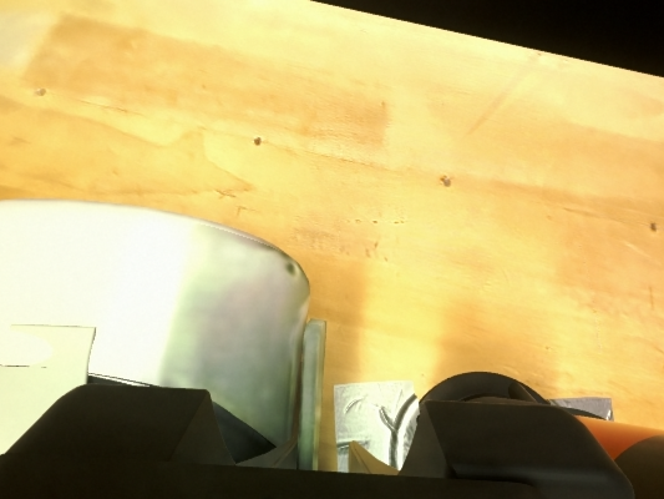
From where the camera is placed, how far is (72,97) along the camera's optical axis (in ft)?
0.803

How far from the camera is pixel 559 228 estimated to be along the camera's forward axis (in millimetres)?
252

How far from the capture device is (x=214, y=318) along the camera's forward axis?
0.125 metres

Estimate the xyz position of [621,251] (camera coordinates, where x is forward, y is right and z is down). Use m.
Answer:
(0.252, 0.202, 0.001)

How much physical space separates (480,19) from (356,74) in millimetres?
449

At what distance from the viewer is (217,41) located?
274mm

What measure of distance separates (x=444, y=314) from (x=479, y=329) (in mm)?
23

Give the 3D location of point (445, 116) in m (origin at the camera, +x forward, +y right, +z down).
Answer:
(0.274, 0.087, -0.103)

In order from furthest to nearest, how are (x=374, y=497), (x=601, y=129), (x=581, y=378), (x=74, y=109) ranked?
(x=601, y=129)
(x=74, y=109)
(x=581, y=378)
(x=374, y=497)

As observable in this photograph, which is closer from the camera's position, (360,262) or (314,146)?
(360,262)

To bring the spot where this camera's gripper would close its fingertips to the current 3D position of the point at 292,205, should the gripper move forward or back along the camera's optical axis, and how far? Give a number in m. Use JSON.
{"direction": "forward", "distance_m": 0.092}

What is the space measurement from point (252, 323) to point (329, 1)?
592 mm

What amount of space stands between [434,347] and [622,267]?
0.487ft

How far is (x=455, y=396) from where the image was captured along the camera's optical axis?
8.03 inches

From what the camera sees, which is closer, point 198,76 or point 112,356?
point 112,356

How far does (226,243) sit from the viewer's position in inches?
5.30

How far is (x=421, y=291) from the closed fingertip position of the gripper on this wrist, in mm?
117

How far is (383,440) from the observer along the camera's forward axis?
19.6 centimetres

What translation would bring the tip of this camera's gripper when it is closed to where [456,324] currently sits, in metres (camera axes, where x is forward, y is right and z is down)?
(0.078, 0.081, -0.035)

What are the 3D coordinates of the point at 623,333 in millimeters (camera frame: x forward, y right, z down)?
(232, 188, 54)

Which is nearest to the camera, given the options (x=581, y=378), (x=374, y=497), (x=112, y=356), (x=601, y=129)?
(x=374, y=497)

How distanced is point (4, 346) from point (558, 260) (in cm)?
29.5

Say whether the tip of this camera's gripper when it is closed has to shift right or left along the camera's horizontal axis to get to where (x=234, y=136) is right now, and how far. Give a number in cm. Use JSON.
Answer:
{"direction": "left", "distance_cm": 6.7}

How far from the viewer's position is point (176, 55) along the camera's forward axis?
266 millimetres

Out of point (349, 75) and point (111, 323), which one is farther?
point (349, 75)

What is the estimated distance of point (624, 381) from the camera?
222 mm

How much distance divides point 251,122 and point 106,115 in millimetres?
102
